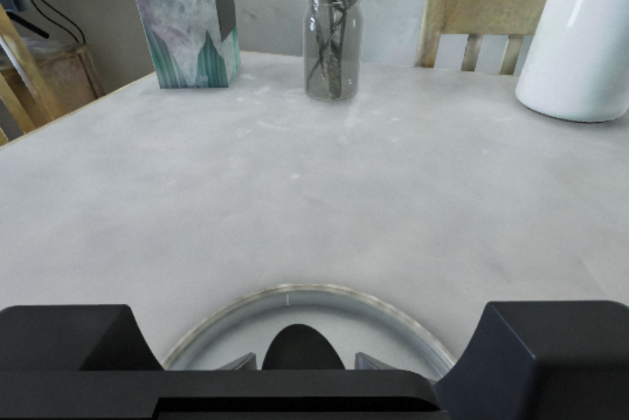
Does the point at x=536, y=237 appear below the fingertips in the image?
No.
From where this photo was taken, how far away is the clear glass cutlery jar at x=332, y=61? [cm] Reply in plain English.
That's 42.4 centimeters.
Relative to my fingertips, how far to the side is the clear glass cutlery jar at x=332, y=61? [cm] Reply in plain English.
Roughly 3.9 centimeters to the right.
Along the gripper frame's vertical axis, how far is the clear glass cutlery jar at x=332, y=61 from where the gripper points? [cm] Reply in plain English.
Offset is 10.5 centimeters up.
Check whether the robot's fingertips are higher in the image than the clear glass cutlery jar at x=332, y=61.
No.
